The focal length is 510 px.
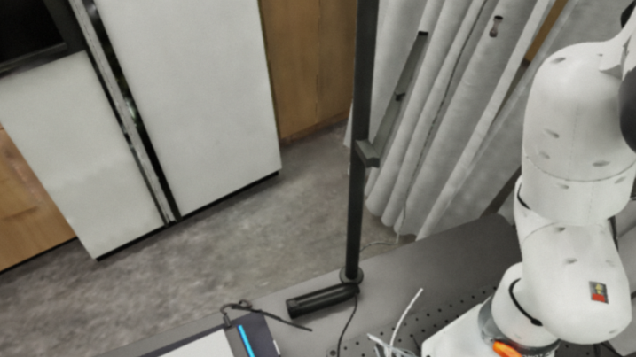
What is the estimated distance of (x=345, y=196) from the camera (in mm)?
2255

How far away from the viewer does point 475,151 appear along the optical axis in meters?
1.404

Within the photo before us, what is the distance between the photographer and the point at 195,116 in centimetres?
181.7

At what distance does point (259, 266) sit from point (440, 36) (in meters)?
1.168

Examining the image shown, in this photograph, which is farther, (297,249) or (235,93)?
(297,249)

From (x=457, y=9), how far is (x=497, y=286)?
64.2cm

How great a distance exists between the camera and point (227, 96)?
6.021 feet

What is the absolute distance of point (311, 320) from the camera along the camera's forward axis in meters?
1.027

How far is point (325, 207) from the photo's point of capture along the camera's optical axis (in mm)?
2220

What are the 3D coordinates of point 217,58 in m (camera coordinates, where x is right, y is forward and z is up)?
(-0.335, 1.710, 0.402)

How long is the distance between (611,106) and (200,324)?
0.841m

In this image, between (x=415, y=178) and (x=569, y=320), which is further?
(x=415, y=178)

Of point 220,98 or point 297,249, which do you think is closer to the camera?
point 220,98

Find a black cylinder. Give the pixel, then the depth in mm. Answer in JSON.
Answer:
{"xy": [333, 294], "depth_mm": 1021}

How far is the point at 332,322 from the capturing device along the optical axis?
1021 millimetres

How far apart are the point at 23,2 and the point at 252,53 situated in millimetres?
711

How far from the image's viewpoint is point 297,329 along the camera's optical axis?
1.014 m

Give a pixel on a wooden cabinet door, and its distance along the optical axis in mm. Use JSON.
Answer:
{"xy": [300, 13], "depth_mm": 1948}

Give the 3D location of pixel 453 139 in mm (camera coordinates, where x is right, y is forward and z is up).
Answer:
(406, 1543, 117)
